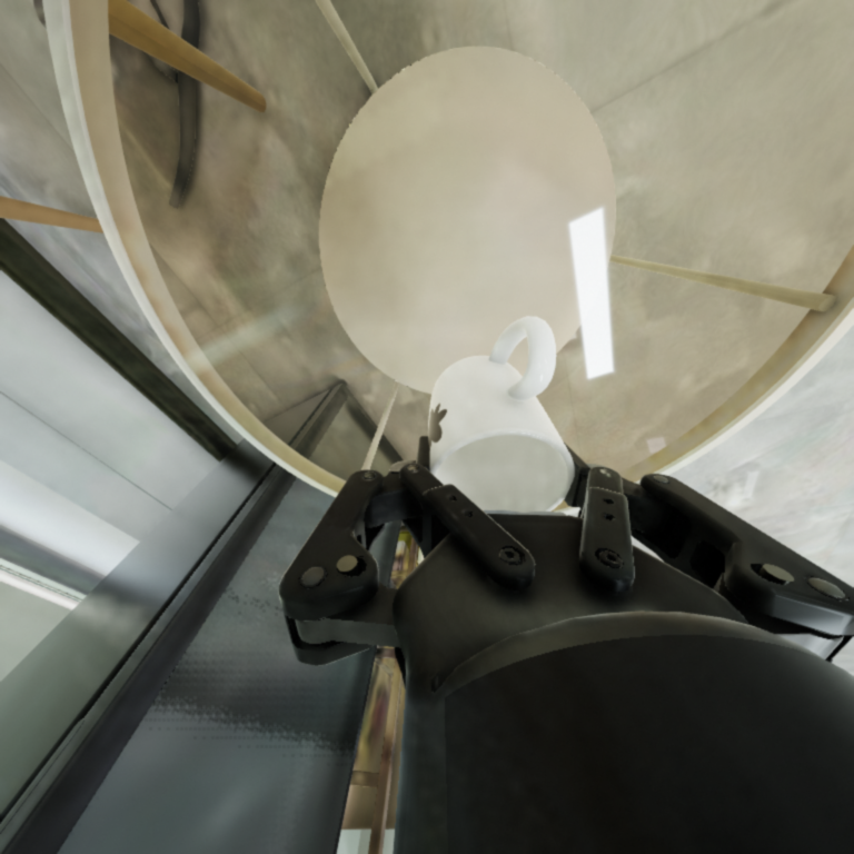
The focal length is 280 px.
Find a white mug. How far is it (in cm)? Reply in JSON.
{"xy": [527, 455], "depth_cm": 17.6}
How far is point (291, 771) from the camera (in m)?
0.366
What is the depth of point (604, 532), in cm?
7.8
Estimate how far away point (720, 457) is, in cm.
84.3
